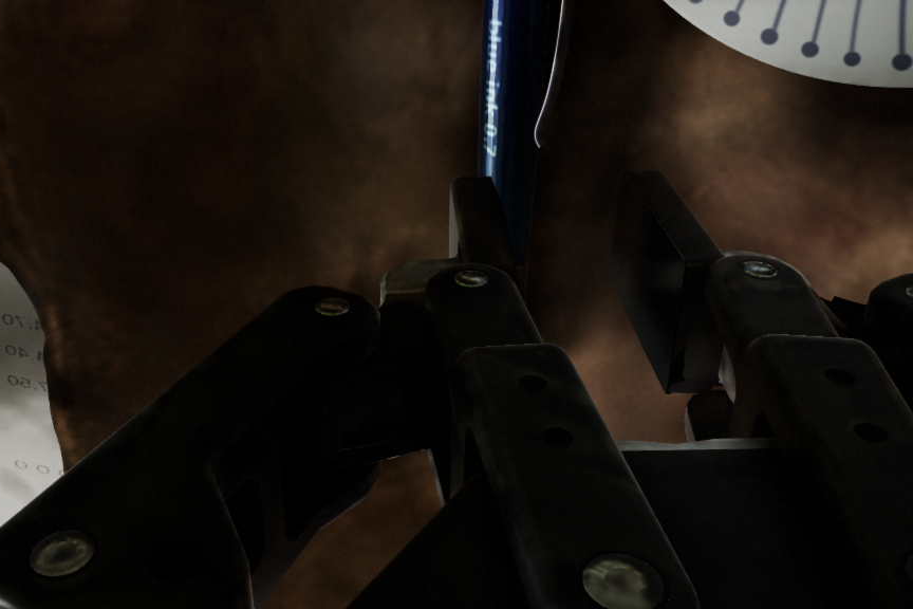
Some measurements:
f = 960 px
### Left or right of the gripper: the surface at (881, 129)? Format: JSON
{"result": "right"}

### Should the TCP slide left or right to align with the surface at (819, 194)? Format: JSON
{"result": "right"}

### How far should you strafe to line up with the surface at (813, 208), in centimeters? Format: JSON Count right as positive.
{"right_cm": 5.1}

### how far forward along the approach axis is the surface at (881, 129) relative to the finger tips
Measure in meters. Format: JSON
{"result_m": 0.009}

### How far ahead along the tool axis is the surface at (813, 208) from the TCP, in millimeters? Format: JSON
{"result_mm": 13}

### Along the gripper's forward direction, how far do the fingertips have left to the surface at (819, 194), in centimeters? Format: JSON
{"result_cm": 1.3}

